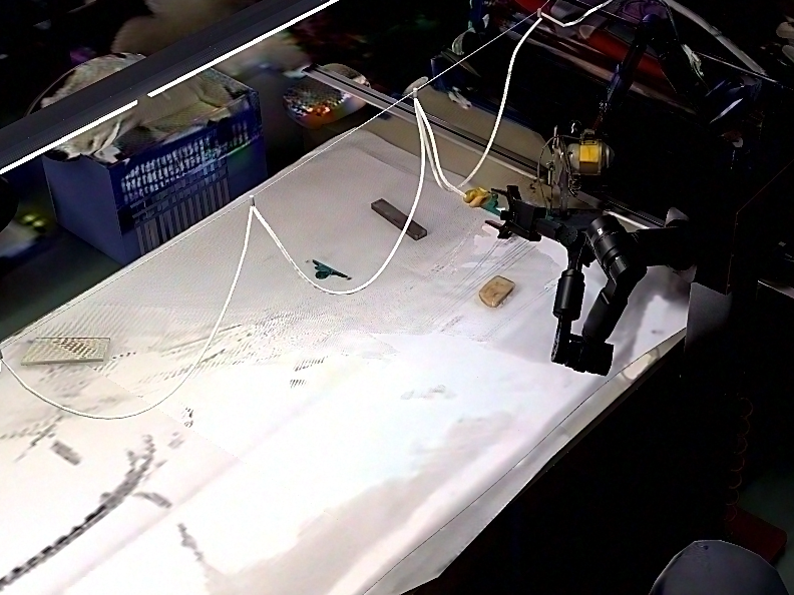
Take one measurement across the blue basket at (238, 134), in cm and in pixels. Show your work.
True size ≈ 92.9 cm
Opposite edges: (59, 224), (260, 116)
Size in the image = √((260 − 59)² + (224 − 116)²) = 228 px
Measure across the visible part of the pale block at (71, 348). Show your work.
True size ≈ 22.6 cm
Opposite edges: (27, 351), (108, 347)
Size in the image = √((108 − 27)² + (351 − 347)²) = 81 px
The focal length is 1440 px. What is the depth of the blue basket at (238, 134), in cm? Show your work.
Depth = focal length × true size ÷ size in the image = 1440 × 92.9 ÷ 228 = 586.7 cm
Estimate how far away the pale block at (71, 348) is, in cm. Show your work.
Depth = focal length × true size ÷ size in the image = 1440 × 22.6 ÷ 81 = 401.8 cm
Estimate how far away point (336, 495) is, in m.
3.705
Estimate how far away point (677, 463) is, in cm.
428.8
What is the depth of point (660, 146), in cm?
495.8
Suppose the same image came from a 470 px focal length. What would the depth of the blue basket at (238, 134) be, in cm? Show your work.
Depth = focal length × true size ÷ size in the image = 470 × 92.9 ÷ 228 = 191.5 cm
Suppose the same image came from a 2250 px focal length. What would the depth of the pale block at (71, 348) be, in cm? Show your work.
Depth = focal length × true size ÷ size in the image = 2250 × 22.6 ÷ 81 = 627.8 cm
